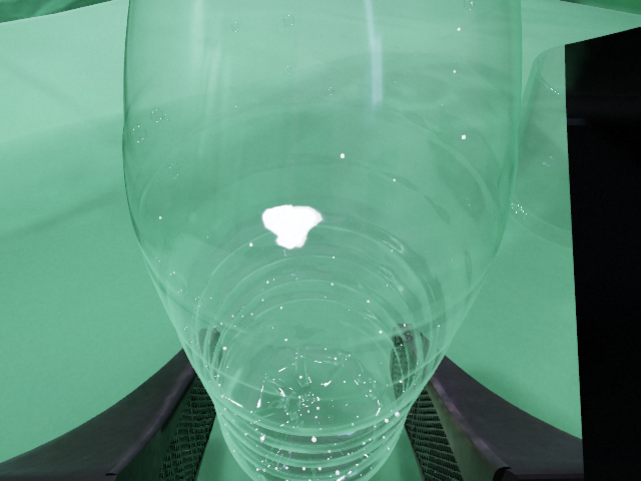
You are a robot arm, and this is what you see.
how far the spot at pixel (x=24, y=182) from gripper fingers
(in centimeters) Roughly is fine. Return JSON. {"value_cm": 21}
Ignoring left-right and up-down, how far ahead of the fingers along the approach axis is the spot at pixel (x=18, y=397)? (in centimeters) Roughly is fine. Return JSON. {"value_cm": 1}
Would a 9.4 centimeters advance of the TCP along its approach vector fall short of the spot at pixel (x=120, y=99)? Return JSON. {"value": true}
Where does the spot at pixel (x=120, y=99) sit, left or right, with respect to the gripper? Return JSON. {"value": "left"}
Which direction and how far sideways to align the fingertips with the spot at pixel (x=18, y=397)? (in centimeters) Roughly is fine. Return JSON. Use signs: + is right. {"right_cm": -11}
Should the gripper go up or down in the onboard camera view so it's aimed squarely at the spot at pixel (x=18, y=397)? Return JSON. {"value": "down"}
